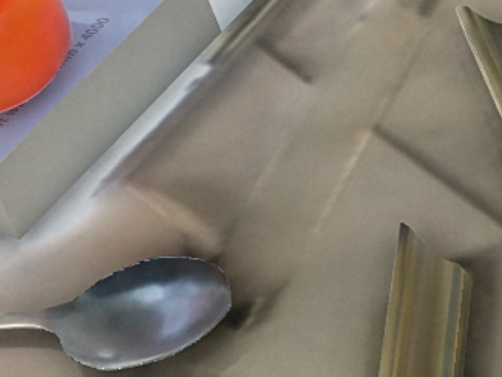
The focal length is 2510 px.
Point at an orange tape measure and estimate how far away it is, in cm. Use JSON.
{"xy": [14, 33], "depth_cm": 88.4}
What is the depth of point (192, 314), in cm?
80.6
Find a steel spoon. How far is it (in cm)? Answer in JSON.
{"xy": [193, 289], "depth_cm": 81.4}
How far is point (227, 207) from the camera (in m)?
0.85
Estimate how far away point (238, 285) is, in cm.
81.7
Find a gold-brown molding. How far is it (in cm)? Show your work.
Position in the image: (445, 289)
Edges: (389, 299), (469, 310)
Span in the image = sqrt((469 - 389)**2 + (310 - 299)**2) = 81 px
Real span ~ 2.4 cm
Depth = focal length * real span / span in the image = 2510 * 2.4 / 81 = 74.4 cm
